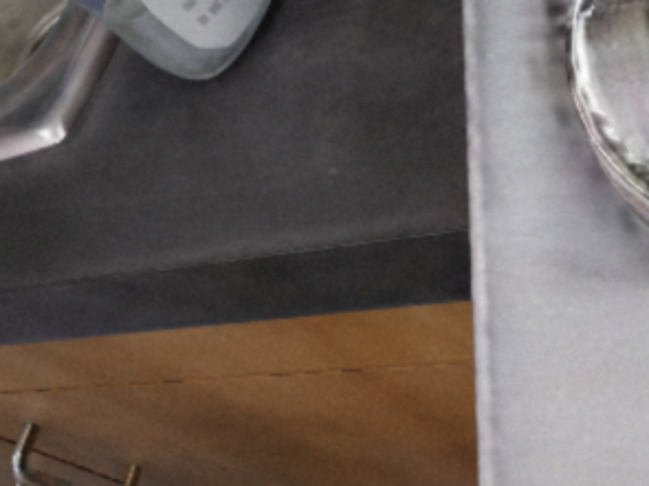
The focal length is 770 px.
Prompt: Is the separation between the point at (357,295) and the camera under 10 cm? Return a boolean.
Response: false

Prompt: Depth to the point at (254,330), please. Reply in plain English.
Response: The image puts the point at (254,330) at a depth of 34.4 cm.

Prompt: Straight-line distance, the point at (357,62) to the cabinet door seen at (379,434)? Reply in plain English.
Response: The segment joining the point at (357,62) and the cabinet door seen at (379,434) has a length of 26.8 cm.

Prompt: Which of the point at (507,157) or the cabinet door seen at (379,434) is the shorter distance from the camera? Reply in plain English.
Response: Between the cabinet door seen at (379,434) and the point at (507,157), the nearer to the camera turns out to be the point at (507,157).

